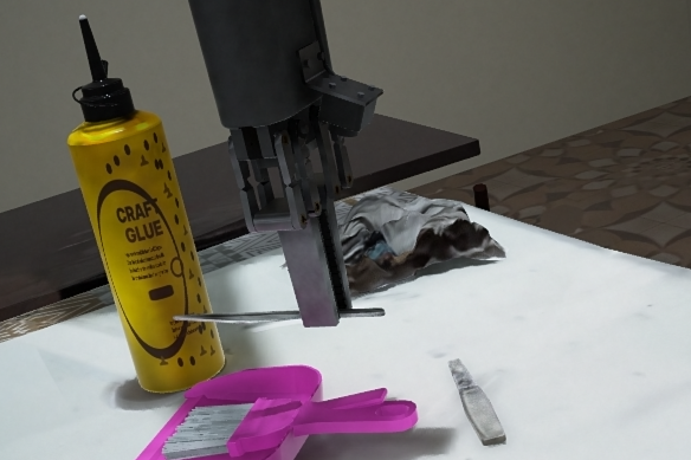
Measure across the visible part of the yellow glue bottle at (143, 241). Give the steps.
Actual size: about 18.6 cm
Endpoints: (111, 119), (183, 390)
Size in the image = sqrt((183 - 111)^2 + (390 - 119)^2) = 280 px
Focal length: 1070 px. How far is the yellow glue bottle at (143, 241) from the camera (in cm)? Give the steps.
Distance = focal length * actual size / size in the image = 1070 * 18.6 / 280 = 71.1 cm
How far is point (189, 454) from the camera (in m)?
0.62
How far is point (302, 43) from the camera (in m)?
0.56
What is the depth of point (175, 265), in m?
0.70
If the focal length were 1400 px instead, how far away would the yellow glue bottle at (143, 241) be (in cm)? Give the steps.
Distance = focal length * actual size / size in the image = 1400 * 18.6 / 280 = 93.0 cm
